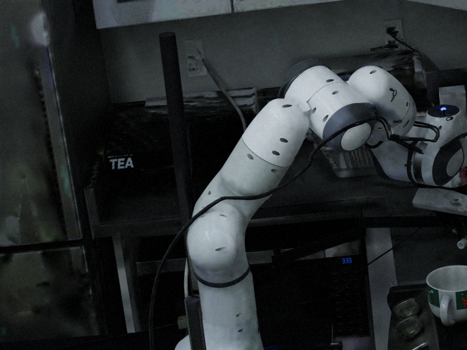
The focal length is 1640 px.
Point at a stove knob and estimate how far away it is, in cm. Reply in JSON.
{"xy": [408, 324], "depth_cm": 347.9}
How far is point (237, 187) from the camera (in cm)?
314.5
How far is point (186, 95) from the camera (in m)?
4.61
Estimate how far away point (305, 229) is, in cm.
437.0
